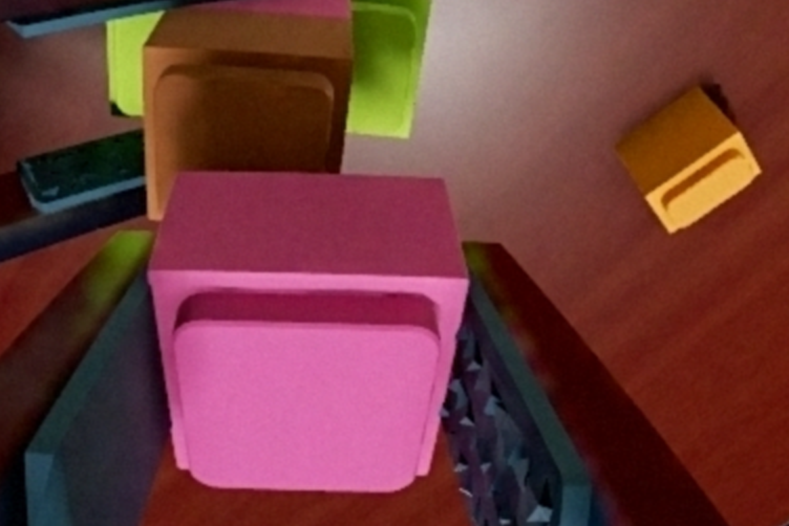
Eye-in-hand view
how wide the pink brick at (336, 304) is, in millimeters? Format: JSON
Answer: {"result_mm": 31}
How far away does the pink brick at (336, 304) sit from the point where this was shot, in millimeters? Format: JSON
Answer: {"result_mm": 74}
